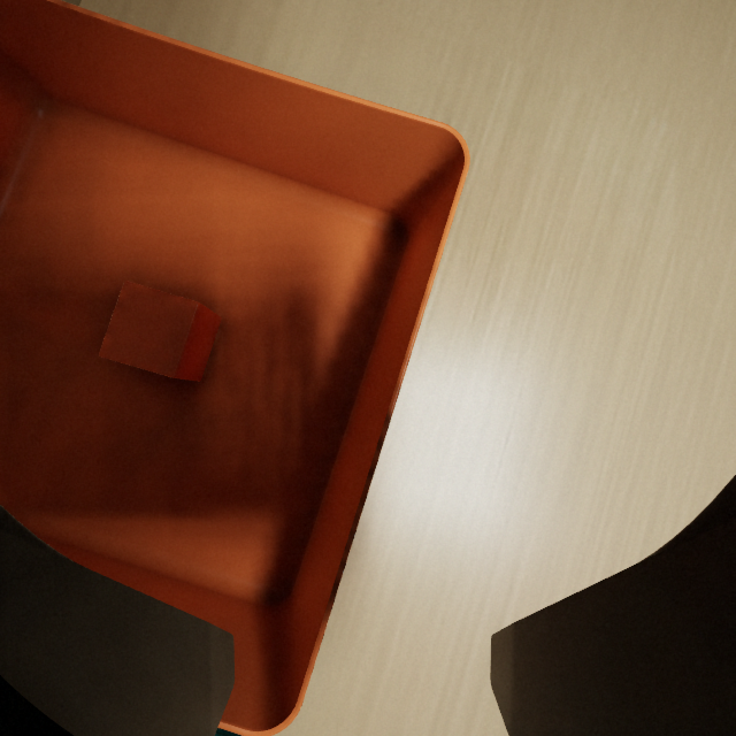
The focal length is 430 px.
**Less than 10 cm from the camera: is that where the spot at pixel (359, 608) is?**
No

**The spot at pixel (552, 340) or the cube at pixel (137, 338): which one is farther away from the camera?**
The spot at pixel (552, 340)

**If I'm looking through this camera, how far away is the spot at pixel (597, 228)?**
Approx. 20.4 cm

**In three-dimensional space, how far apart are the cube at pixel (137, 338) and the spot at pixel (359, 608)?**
Approx. 14.5 cm

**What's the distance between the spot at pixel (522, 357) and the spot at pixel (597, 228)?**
Approx. 7.3 cm

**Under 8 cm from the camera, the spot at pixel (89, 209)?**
No

